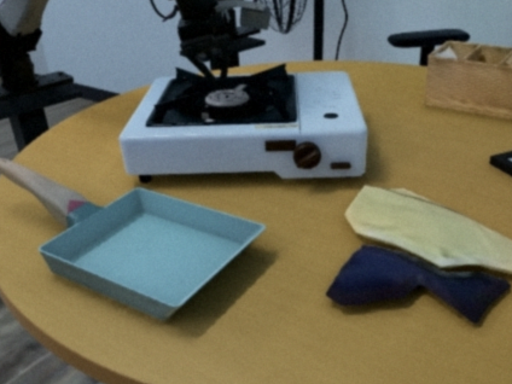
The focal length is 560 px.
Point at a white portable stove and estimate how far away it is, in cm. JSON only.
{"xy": [283, 151], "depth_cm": 75.7}
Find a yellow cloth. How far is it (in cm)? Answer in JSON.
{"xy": [411, 227], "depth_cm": 64.2}
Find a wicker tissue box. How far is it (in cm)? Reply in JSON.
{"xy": [452, 81], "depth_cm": 99.0}
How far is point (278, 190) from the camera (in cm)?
77.3
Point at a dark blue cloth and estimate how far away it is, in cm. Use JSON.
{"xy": [379, 277], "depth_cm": 57.3}
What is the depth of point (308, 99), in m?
0.851
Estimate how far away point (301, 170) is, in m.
0.772
